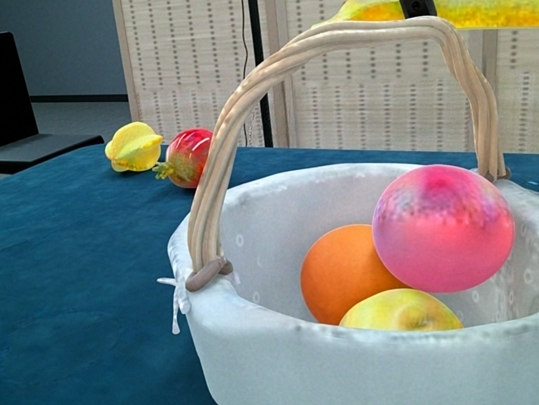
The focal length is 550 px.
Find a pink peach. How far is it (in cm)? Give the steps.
Pixel: (423, 225)
Endpoints: (372, 228), (514, 228)
Size in the image = 514 - 372 = 142 px
True size ~ 7.3 cm
Depth = focal length * true size / size in the image = 550 * 7.3 / 142 = 28.3 cm
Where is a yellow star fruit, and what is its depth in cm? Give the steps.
Pixel: (134, 143)
Endpoints: (117, 171), (151, 128)
Size in the image = sqrt((151 - 117)**2 + (171 - 128)**2) = 55 px
True size ~ 8.8 cm
Depth = focal length * true size / size in the image = 550 * 8.8 / 55 = 88.0 cm
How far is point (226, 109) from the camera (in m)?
0.247
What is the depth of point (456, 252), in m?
0.273
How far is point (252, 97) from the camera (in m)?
0.245
